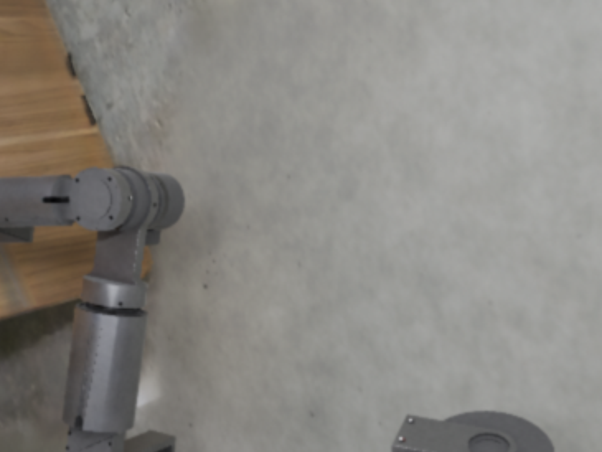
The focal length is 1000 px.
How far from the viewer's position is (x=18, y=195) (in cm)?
91.9

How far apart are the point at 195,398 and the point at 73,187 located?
21.68 inches

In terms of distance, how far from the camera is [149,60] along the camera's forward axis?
1325 mm

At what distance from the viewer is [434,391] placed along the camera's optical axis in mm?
1106

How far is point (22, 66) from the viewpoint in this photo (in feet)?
4.491

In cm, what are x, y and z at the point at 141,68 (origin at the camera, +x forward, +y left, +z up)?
(133.9, 21.1, 20.7)

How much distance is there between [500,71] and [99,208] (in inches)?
16.12

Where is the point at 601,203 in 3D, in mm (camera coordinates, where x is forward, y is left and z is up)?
(939, -284, 21)

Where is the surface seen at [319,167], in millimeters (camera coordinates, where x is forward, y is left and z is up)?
(1163, -21, 67)

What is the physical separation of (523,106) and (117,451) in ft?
1.699

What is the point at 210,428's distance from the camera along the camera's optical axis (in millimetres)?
1376

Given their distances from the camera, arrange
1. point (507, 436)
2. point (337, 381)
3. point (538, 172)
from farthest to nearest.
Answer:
point (337, 381) > point (538, 172) > point (507, 436)

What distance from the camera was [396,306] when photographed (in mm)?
1122

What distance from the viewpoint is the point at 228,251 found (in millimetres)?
1289

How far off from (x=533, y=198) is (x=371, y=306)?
249 mm

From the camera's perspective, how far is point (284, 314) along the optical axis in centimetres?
124.1

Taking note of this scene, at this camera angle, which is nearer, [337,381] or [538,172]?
[538,172]

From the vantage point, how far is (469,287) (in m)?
1.053

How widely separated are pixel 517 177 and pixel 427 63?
0.153 metres

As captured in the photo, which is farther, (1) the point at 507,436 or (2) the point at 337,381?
(2) the point at 337,381

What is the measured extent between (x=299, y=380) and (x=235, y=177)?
26.7cm

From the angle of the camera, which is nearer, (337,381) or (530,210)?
(530,210)

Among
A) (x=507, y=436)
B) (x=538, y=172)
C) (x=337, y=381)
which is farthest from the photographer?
(x=337, y=381)
